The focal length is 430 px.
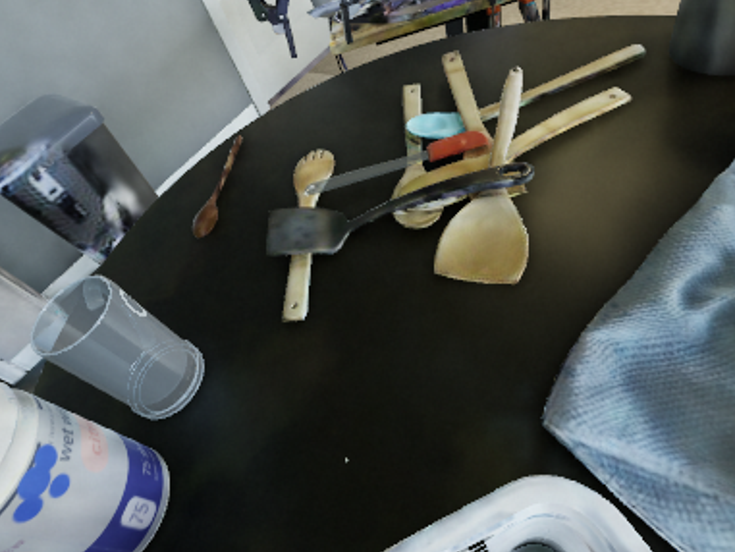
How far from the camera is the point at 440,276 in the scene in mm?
467

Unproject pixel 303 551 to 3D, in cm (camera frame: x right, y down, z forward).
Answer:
(-5.3, 22.1, 34.1)

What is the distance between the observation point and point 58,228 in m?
1.332

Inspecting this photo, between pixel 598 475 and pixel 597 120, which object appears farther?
pixel 597 120

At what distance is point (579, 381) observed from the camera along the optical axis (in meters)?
0.354

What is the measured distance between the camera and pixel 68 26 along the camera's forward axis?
4.960 ft

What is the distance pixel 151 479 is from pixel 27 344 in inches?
66.12

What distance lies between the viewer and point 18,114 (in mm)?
1401

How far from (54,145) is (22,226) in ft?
2.076

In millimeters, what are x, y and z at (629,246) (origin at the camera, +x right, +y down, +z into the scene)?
(245, -28, 435)

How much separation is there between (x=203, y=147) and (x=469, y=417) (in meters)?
2.128

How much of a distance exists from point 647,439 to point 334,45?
900mm

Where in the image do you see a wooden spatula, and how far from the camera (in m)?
(485, 244), 0.468 m

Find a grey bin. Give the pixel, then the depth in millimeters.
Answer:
(31, 161), 1193 millimeters

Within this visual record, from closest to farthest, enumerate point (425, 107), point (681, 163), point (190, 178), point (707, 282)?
point (707, 282) → point (681, 163) → point (425, 107) → point (190, 178)

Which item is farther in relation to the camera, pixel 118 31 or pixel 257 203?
pixel 118 31

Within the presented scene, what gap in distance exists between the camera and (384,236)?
522mm

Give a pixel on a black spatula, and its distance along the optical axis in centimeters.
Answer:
(282, 240), 53.0 centimeters

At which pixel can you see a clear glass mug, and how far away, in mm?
(157, 367), 404 mm

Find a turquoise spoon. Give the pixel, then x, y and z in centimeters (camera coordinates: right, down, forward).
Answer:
(579, 76), at (27.0, -25.8, 58.6)

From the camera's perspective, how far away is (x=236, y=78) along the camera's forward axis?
7.011 ft

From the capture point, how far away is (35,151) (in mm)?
1202

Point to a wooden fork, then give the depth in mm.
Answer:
(296, 276), 508 mm
